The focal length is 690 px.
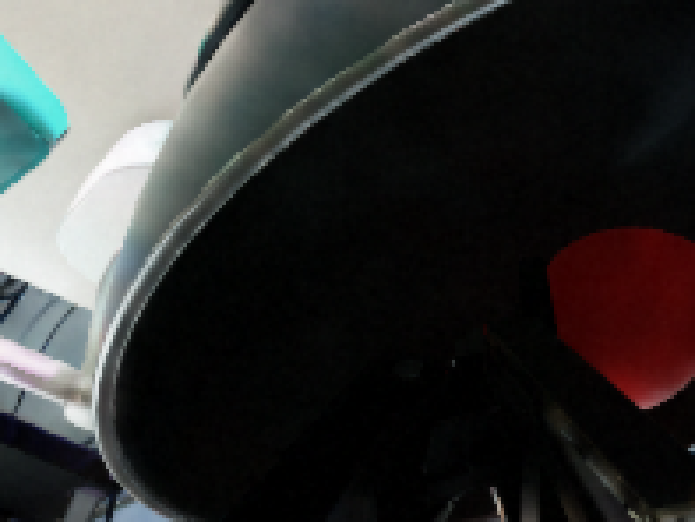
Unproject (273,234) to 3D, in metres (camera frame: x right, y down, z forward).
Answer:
(-0.012, -0.008, 0.156)

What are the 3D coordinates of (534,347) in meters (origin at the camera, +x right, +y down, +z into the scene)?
(0.030, 0.012, 0.105)

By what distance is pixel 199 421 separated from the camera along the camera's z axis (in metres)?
0.139

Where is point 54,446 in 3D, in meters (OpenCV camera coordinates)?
(-0.468, 0.291, 1.536)

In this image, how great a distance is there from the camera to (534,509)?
0.100m

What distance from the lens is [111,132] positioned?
0.208 metres

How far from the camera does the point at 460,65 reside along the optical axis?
0.466 feet

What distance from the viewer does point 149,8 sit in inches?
6.84

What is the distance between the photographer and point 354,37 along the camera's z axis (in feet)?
0.193

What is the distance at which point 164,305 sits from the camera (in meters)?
0.124

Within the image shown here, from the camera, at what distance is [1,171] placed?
0.097 m

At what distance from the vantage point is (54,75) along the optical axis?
7.72 inches
